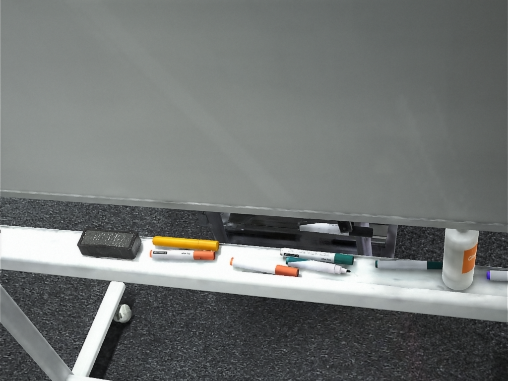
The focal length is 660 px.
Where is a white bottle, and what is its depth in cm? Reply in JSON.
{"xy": [463, 276], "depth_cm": 113.1}
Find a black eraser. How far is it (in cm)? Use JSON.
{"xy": [129, 239], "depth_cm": 134.1}
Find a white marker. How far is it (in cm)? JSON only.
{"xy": [248, 264], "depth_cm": 126.4}
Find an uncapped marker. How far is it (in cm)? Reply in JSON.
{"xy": [310, 265], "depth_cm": 123.9}
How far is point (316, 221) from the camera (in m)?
2.201
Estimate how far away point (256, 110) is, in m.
0.906
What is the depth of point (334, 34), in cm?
78.0
